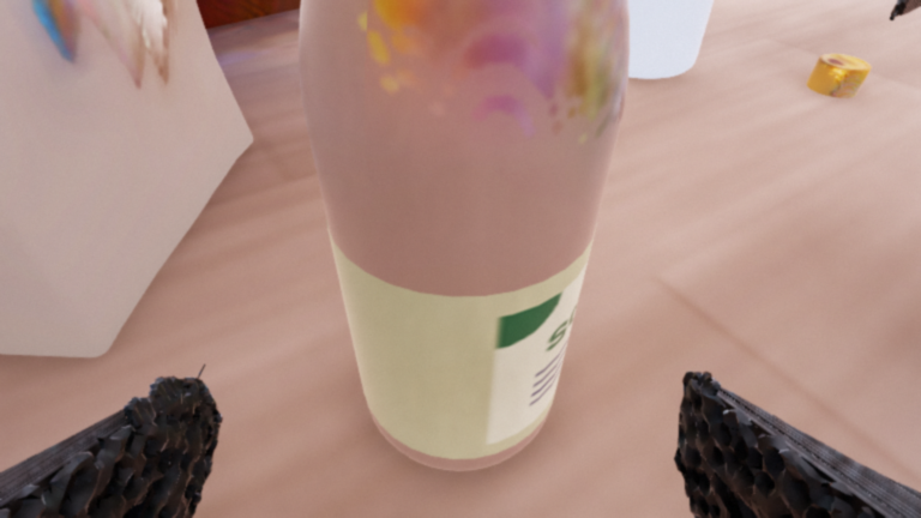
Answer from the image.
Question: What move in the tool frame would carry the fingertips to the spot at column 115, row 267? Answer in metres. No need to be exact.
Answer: Move the gripper 0.12m left, 0.02m down and 0.09m forward.

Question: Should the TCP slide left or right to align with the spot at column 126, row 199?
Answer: The answer is left.

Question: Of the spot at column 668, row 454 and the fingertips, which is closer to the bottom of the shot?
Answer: The spot at column 668, row 454 is closer to the bottom edge than the fingertips.

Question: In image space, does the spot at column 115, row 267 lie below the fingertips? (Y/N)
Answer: N.

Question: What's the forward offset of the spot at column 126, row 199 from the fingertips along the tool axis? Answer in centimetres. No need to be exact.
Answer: 11cm along the approach axis.

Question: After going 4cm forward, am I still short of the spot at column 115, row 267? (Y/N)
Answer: Y

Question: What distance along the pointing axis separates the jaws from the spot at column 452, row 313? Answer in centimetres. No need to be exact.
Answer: About 1cm, forward only.

